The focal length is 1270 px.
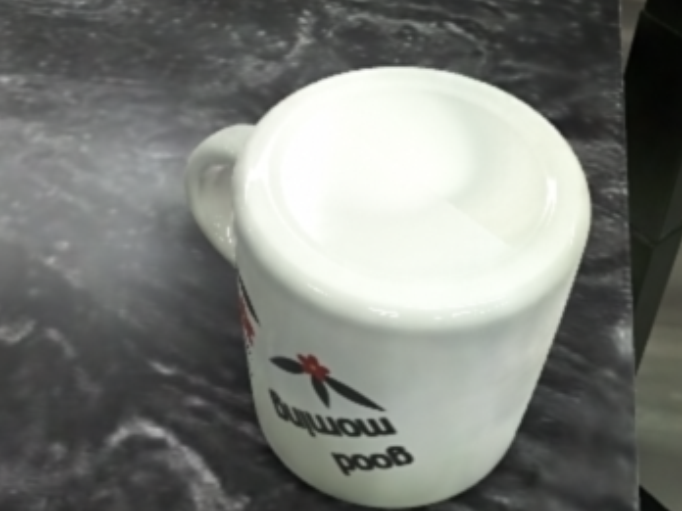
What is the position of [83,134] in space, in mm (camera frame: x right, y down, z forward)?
(-101, -48, 504)

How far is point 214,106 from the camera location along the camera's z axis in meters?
0.518

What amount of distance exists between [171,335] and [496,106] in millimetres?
144

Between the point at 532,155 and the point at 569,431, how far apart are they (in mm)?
109

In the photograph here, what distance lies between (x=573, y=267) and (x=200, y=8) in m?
0.279

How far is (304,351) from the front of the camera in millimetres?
341

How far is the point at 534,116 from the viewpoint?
366 mm

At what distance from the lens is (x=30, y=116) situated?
1.671ft

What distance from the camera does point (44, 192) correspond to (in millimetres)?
482

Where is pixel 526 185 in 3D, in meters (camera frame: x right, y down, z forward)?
(0.051, -0.019, 0.348)

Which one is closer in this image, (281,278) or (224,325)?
(281,278)

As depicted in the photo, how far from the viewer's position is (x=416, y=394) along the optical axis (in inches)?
13.43

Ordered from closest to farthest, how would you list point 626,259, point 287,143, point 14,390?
1. point 287,143
2. point 14,390
3. point 626,259

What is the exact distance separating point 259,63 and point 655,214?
668 mm

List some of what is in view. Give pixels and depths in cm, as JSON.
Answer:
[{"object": "white mug", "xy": [365, 386], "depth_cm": 34.1}]

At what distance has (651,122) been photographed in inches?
42.42

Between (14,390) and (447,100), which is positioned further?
(14,390)

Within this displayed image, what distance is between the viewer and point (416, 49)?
21.58 inches
